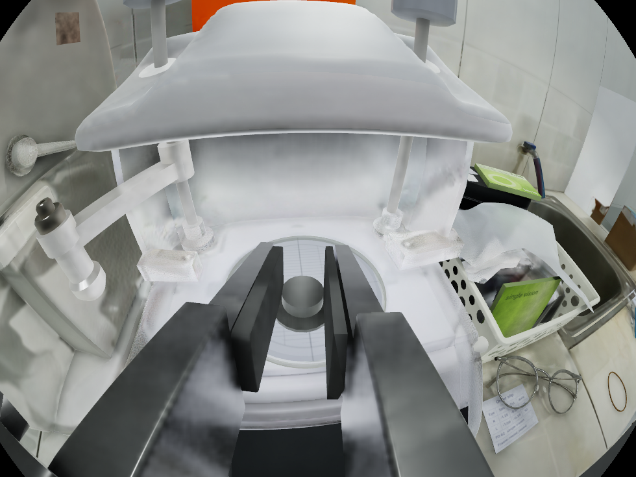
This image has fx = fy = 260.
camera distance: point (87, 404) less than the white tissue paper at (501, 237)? yes
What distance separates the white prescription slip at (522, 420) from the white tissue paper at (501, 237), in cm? A straight line from the white prescription slip at (522, 420) to the white tissue paper at (501, 237) would be 18.8 centimeters long.
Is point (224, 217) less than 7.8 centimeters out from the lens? no
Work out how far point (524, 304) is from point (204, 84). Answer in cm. The direct distance between point (524, 304) and point (204, 84) works out to 27.9 centimeters.
